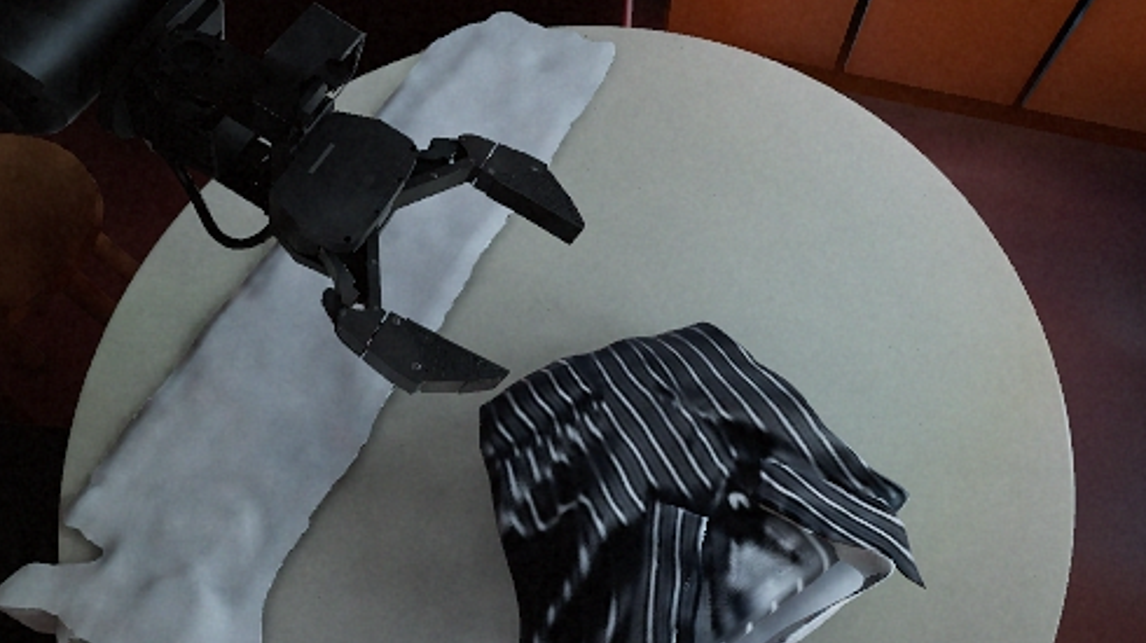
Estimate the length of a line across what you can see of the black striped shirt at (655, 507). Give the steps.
Physical size: about 24.7 cm
Edge pixels: (498, 535), (876, 470)
Size in pixels = sqrt((876 - 498)^2 + (535 - 470)^2) = 384 px
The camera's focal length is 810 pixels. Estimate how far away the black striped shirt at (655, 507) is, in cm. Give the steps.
Depth = focal length * physical size / size in pixels = 810 * 24.7 / 384 = 52.1 cm
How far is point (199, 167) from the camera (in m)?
0.50
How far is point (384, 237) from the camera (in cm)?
71.2
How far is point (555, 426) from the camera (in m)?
0.54
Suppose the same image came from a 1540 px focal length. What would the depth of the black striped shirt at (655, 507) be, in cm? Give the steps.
Depth = focal length * physical size / size in pixels = 1540 * 24.7 / 384 = 99.1 cm
